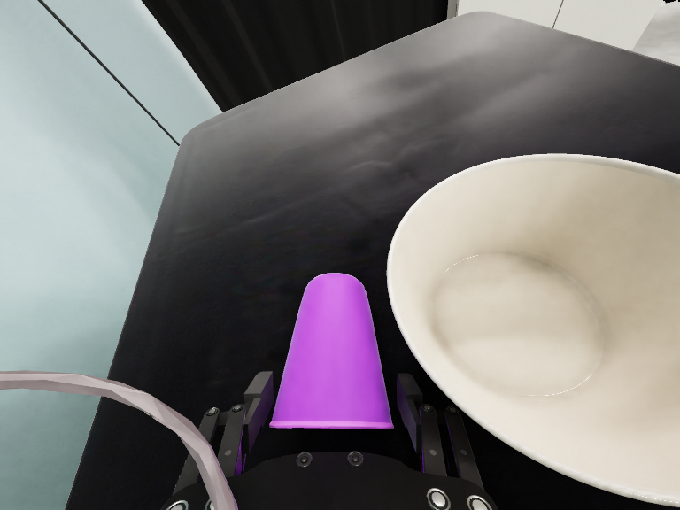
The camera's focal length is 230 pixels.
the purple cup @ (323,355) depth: 0.113 m
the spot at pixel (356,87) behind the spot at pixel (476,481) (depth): 0.294 m
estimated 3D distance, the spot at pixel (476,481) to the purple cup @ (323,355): 0.069 m
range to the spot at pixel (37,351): 0.371 m
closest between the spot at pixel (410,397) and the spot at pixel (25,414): The spot at pixel (410,397)
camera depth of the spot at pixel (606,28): 1.085 m
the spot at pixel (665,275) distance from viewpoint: 0.102 m
